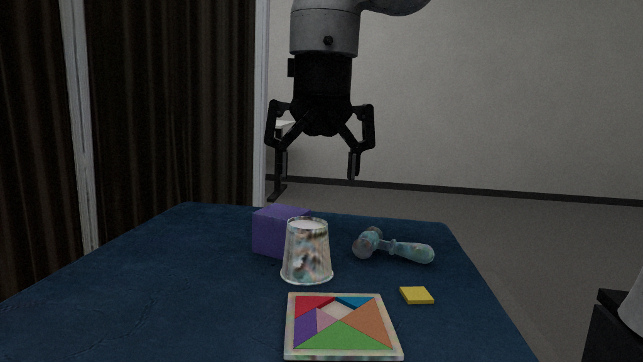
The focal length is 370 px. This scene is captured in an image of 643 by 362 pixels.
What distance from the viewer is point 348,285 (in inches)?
20.39

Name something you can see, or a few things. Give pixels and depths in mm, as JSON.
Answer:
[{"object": "green triangle tile", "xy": [338, 337], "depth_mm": 391}, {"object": "purple parallelogram tile", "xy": [306, 329], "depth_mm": 402}, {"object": "red triangle tile", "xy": [300, 307], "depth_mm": 444}, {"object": "orange triangle tile", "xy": [362, 321], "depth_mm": 420}, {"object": "toy hammer", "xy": [374, 237], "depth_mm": 619}, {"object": "tangram puzzle tray", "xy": [324, 355], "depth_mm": 362}]

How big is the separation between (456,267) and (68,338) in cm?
52.2

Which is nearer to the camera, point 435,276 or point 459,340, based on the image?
point 459,340

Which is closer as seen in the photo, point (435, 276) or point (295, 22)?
point (295, 22)

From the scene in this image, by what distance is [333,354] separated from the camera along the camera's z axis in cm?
36.4

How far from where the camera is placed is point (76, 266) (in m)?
0.535

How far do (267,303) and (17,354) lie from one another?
25.1 centimetres

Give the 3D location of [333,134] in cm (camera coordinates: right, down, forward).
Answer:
(1.6, -6.1, 49.0)

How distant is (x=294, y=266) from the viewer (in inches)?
20.12

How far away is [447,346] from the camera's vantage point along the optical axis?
1.305 ft

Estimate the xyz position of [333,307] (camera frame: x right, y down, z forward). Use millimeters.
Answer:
(14, 157, 457)

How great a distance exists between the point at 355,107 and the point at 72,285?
0.440m

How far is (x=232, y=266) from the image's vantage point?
56.0 cm

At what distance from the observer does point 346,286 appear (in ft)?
1.692

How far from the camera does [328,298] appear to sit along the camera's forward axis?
0.466m

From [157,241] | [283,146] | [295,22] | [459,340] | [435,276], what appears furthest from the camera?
[157,241]

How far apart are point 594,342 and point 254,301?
457 millimetres
